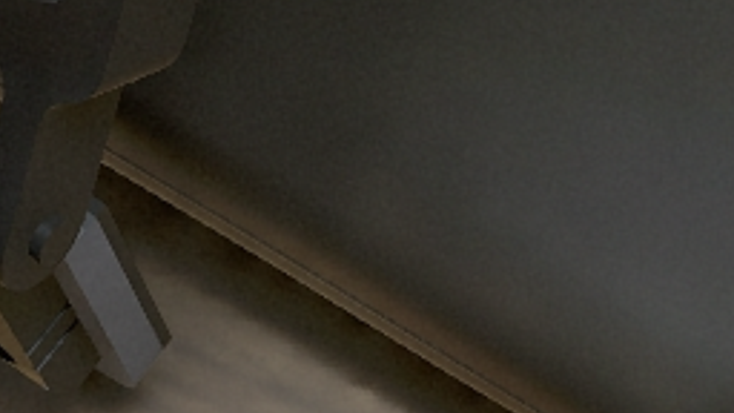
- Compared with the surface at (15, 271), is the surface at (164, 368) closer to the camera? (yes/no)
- No.
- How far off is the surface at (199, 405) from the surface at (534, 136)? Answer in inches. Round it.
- Around 2 in, point to point.
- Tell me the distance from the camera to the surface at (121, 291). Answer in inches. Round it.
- About 11 in from the camera.
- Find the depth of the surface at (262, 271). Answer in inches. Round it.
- Depth: 12 in.
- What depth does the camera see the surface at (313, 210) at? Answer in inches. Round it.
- Roughly 10 in from the viewpoint.
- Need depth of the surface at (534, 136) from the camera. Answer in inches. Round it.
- Looks like 10 in.
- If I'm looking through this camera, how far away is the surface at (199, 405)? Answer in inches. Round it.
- About 11 in from the camera.
